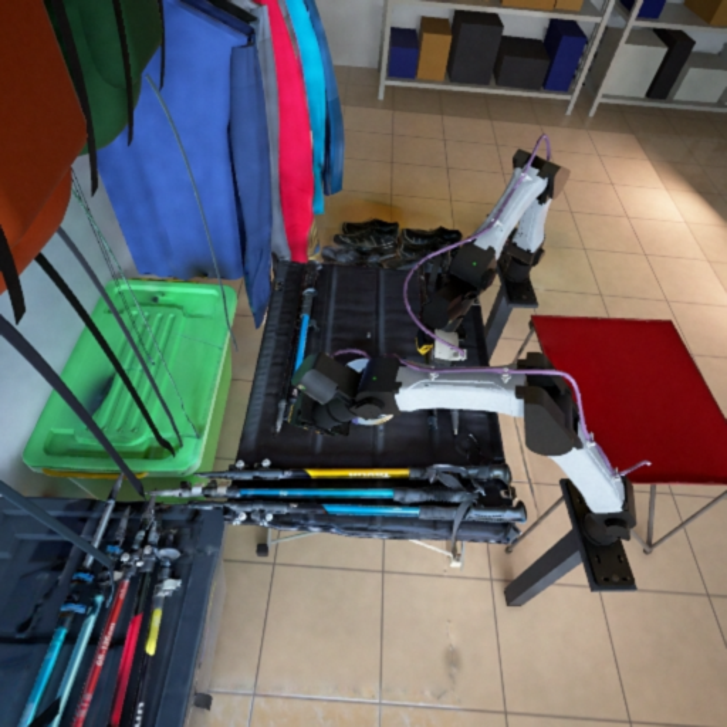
[INFO] farther item, pixel 208,164 vs pixel 567,273: pixel 567,273
[INFO] viewer distance to the yellow trekking pole at 419,474: 0.97 metres
[INFO] pixel 527,261 depth from viewpoint: 1.26 metres
[INFO] Distance (pixel 270,668, the yellow trekking pole at 419,474): 0.66 metres
